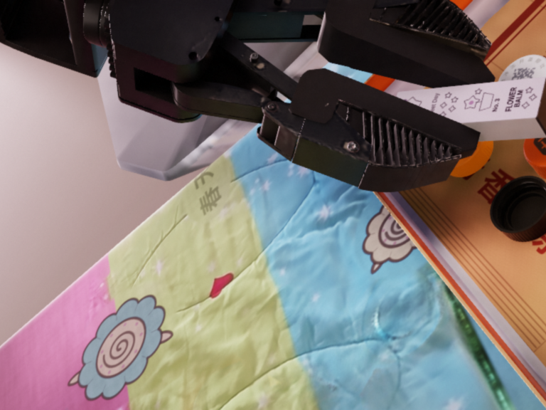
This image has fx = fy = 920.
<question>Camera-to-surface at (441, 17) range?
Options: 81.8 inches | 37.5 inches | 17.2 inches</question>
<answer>17.2 inches</answer>
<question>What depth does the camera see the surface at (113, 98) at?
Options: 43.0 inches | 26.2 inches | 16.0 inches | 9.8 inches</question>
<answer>43.0 inches</answer>
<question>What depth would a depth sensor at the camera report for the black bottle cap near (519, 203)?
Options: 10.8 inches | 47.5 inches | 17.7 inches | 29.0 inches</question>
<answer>17.7 inches</answer>
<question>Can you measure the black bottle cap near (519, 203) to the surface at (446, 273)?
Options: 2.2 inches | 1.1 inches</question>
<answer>2.2 inches</answer>
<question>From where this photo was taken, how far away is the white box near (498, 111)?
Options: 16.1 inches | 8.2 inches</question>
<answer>16.1 inches</answer>
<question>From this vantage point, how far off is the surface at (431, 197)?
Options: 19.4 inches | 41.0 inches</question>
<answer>19.4 inches</answer>
